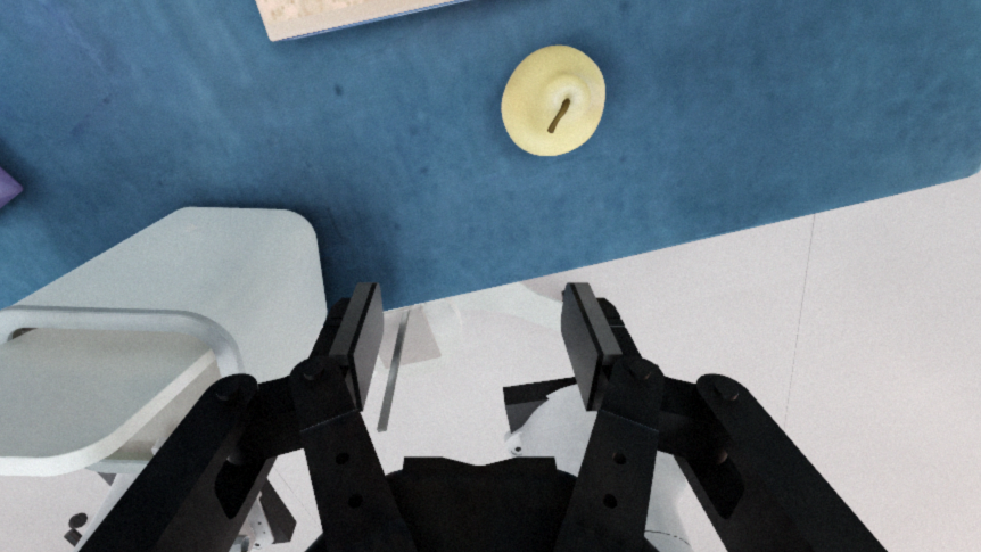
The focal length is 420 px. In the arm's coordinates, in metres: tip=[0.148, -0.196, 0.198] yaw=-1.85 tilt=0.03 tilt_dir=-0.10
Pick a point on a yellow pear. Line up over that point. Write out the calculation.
Yellow pear: pixel (535, 114)
Going straight down, the gripper lands at: (468, 144)
Offset right in the image ≈ 0.041 m
Offset up in the image ≈ 0.038 m
Image right, in the arm's axes = (cos(yaw), sin(yaw)) = (cos(-1.85), sin(-1.85)) = (-0.276, -0.961)
Image up, in the arm's axes = (-sin(yaw), cos(yaw)) = (0.961, -0.276)
Move = offset right · image right + offset up · image up = 0.041 · (-0.276, -0.961) + 0.038 · (0.961, -0.276) = (0.025, -0.050) m
New position = tip + move = (0.148, -0.196) + (0.025, -0.050) = (0.173, -0.246) m
Distance to move = √(0.025² + (-0.050)²) = 0.056 m
Already lined up (within 0.02 m)? 0.056 ≥ 0.02, so no
